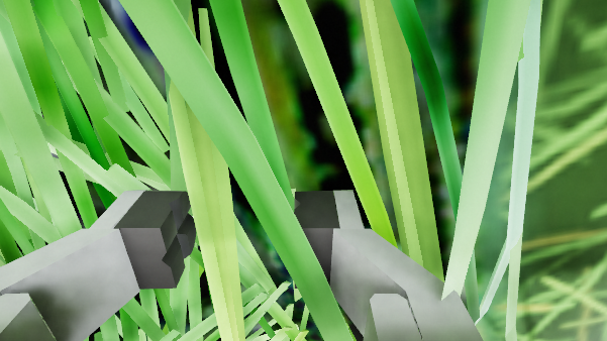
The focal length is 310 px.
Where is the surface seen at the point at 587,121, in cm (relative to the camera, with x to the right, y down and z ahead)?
(6.4, -1.1, 7.1)

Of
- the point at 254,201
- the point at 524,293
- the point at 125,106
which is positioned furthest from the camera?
the point at 524,293

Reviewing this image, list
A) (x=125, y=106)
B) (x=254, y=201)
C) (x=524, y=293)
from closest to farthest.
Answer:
1. (x=254, y=201)
2. (x=125, y=106)
3. (x=524, y=293)

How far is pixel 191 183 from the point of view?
0.250ft

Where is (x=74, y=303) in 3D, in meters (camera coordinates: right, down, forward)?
(-0.043, 0.025, 0.058)

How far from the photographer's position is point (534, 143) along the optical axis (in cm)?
7.3

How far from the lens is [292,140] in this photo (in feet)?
0.256

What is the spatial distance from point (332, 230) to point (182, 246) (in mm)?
40

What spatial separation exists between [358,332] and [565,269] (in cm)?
7.1

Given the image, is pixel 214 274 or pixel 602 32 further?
pixel 214 274

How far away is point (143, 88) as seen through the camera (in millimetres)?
73

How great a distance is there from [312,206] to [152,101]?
0.046 m

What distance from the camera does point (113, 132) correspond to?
0.075m

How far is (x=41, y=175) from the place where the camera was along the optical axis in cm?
7.1

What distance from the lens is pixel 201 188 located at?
7.7 centimetres

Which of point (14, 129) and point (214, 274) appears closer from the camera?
point (14, 129)

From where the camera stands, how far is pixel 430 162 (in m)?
0.077

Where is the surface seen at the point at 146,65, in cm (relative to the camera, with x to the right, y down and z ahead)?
(-3.7, -2.5, 7.2)

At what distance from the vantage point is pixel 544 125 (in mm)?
71

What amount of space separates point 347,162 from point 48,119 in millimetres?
66

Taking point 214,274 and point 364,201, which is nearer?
point 364,201

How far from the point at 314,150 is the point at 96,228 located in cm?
5.0

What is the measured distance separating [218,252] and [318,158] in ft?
0.129
